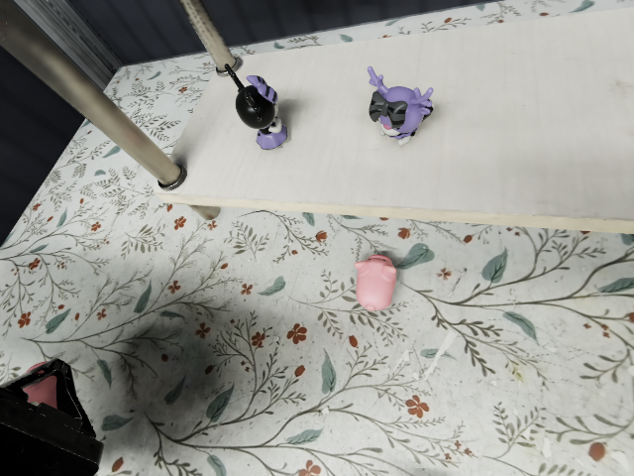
Query: What's the camera depth reading for the pink plastic toy @ [380, 274]? [centimetres]
Result: 23.4
Query: What's the camera depth reading for the spot at [321, 36]? [centimetres]
Result: 44.5
Query: What's the camera depth reading for the purple plastic toy @ [392, 108]? [centimetres]
Result: 20.4
